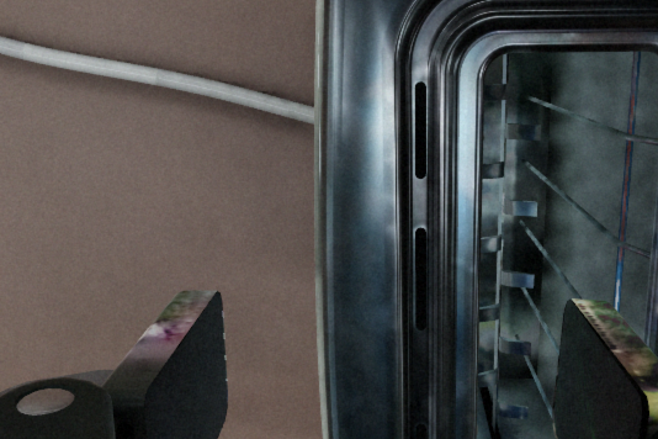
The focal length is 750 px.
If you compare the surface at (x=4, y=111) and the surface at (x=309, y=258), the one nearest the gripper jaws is the surface at (x=309, y=258).
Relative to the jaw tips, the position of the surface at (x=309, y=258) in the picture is higher.
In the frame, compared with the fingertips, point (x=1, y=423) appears lower.
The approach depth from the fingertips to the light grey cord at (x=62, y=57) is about 0.211 m.
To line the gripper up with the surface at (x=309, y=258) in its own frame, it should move 0.037 m to the left and 0.051 m down.
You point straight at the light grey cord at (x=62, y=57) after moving 0.136 m to the left and 0.038 m up.
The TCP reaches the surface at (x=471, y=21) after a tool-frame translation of 0.016 m to the right, 0.049 m up and 0.037 m forward.
